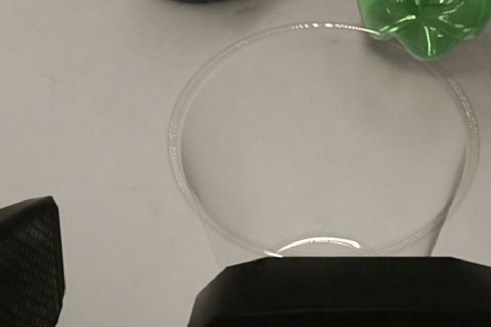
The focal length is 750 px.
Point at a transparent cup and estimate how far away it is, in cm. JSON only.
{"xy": [307, 145], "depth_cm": 22.9}
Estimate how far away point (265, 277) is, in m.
0.042
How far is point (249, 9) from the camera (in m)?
0.345
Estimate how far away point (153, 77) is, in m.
0.315
